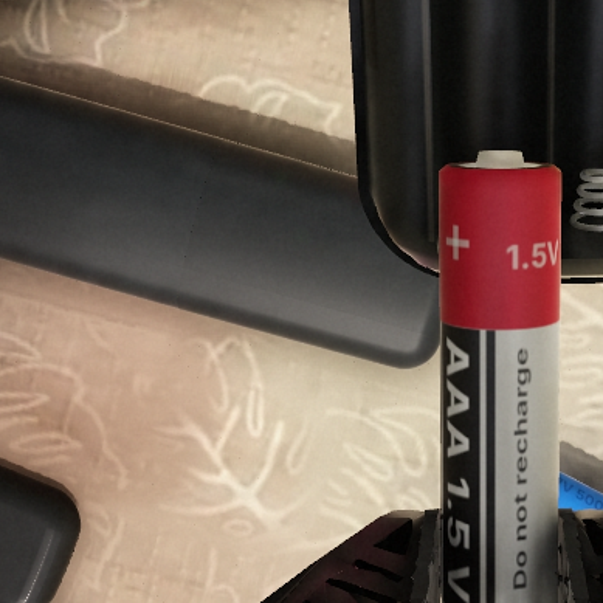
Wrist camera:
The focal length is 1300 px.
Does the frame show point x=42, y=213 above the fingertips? yes
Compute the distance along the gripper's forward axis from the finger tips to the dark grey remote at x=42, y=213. 8.0 inches
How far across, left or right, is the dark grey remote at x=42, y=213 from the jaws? left 4.6 inches
